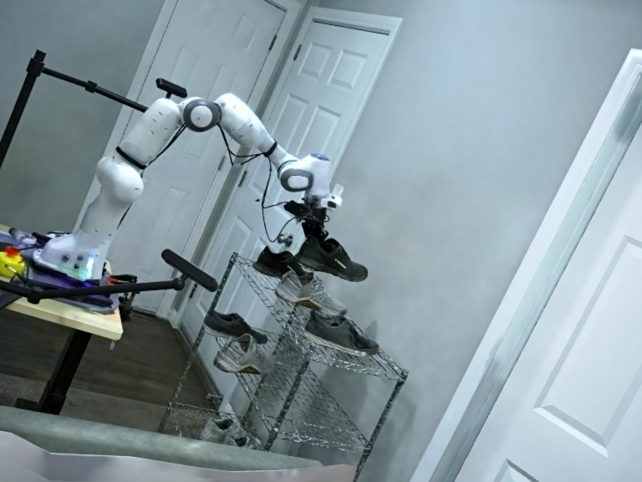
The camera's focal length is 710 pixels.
> How far back from the lens is the spot at pixel (346, 206)? Tell me briefly.
The camera is 3.18m from the spot at pixel (346, 206).
> In this picture, how far from the camera is the black sneaker at (347, 269)? Tell me briefly.
Around 2.59m.
> The metal wire shoe rack at (271, 438) and the spot at pixel (466, 126): which one is nearer to the camera? Tell me briefly.
The metal wire shoe rack at (271, 438) is in front.
> Tell me whether the spot at pixel (114, 399) is closer to the camera than the white sneaker at (236, 356).
No.
> Depth of the spot at pixel (129, 212) from the viewer? Tell me briefly.
4.21m or so.
> Need to know the nearer one: the spot at pixel (226, 291) or the spot at pixel (309, 228). Tell me briefly.
Pretty sure it's the spot at pixel (309, 228).
